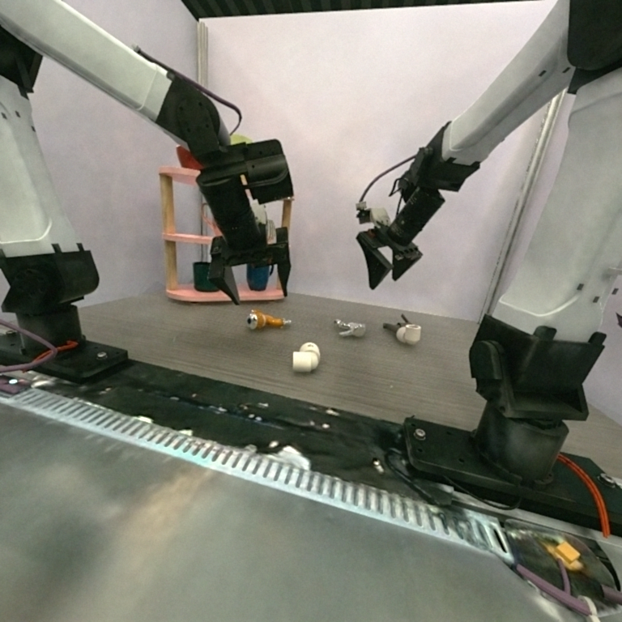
1. Depth estimate for the white pipe elbow @ column 304, row 360, please.
41.5 cm
2. distance camera the orange water faucet @ column 255, row 319
57.7 cm
3. Depth reading at the spot at pixel column 448, row 483?
24.6 cm
4. Camera-to-spot at pixel column 89, row 390 range?
32.0 cm
